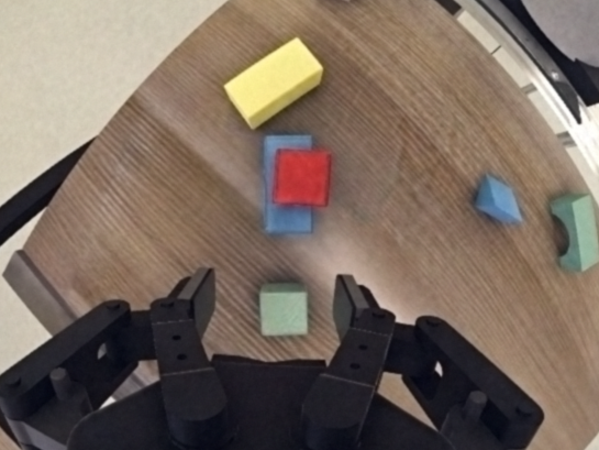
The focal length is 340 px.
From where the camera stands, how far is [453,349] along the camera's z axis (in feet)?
0.296

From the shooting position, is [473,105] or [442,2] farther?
[442,2]

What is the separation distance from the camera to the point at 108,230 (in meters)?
0.232

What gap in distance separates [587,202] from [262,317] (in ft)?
0.910

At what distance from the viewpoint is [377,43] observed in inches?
9.15

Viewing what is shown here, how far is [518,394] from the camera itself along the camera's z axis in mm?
67

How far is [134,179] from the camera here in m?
0.231

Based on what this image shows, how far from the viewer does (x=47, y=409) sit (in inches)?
2.28

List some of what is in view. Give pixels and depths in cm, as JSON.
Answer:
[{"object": "yellow rectangular block", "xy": [275, 70], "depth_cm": 20.2}, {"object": "blue triangular block", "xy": [502, 195], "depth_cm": 22.5}, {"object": "green arch block", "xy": [580, 261], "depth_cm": 21.5}, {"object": "red cube", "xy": [309, 178], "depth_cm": 17.4}, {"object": "green cube", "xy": [280, 313], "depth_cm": 20.9}]

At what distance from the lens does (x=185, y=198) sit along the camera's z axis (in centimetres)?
23.3

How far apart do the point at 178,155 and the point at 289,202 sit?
10.7cm

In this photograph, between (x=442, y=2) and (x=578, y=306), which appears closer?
(x=578, y=306)

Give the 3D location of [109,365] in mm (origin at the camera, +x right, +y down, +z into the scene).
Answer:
(-65, 48, 97)

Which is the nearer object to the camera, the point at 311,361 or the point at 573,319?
the point at 311,361

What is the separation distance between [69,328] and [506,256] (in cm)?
28.9

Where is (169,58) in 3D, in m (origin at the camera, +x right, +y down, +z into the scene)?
(-0.098, -0.129, 0.227)

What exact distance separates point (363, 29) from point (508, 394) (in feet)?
0.833

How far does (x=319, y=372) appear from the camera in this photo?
8.1 centimetres
